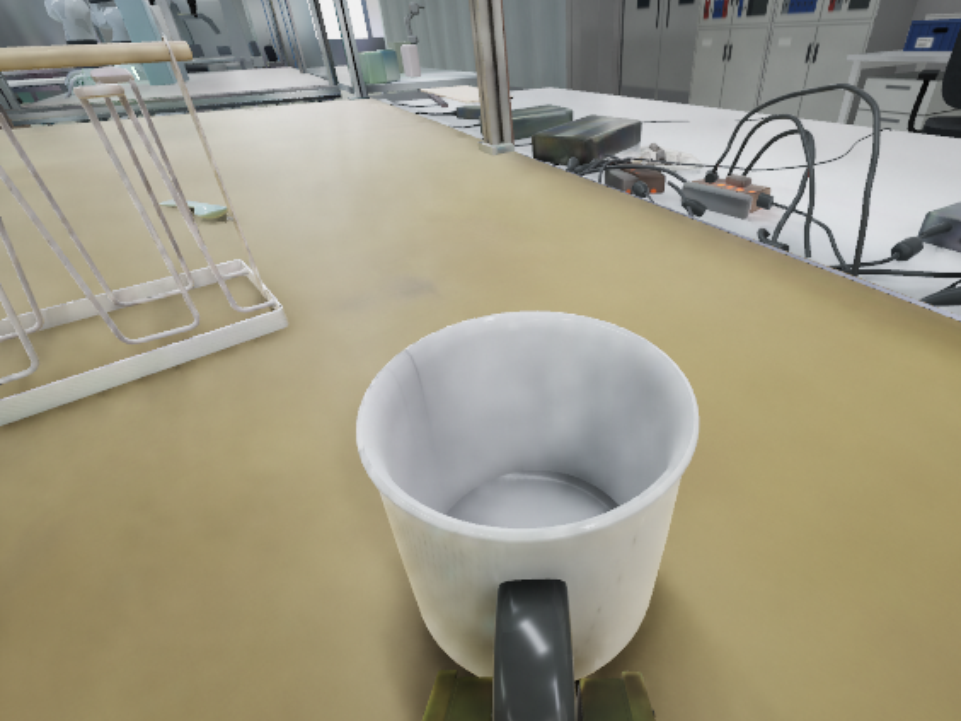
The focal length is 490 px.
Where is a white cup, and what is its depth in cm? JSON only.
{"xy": [547, 466], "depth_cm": 21.3}
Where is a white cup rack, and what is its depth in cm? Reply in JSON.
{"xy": [108, 379], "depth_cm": 29.4}
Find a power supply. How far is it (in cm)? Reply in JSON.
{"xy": [569, 137], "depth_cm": 79.1}
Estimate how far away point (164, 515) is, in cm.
21.5
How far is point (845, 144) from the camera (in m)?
0.90
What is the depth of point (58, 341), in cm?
34.9
